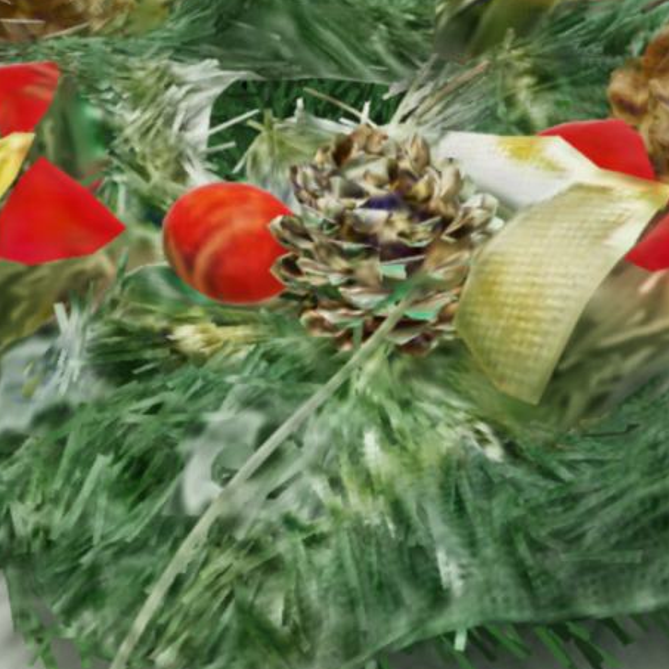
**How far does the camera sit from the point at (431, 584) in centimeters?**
Estimated at 15.1 centimetres.

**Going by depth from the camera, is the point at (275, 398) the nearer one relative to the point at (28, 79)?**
yes

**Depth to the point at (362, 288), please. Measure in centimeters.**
Maybe 17.1 centimetres.

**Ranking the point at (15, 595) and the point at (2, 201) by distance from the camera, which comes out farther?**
The more distant is the point at (2, 201).

